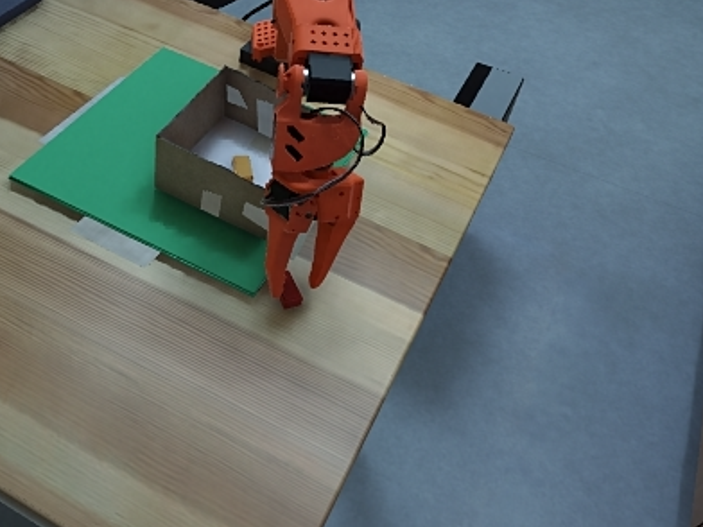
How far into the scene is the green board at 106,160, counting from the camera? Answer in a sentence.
The camera is 0.64 m from the green board at 106,160.
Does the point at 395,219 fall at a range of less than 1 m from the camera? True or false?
True
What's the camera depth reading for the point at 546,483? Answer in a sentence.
I'd estimate 1.33 m.
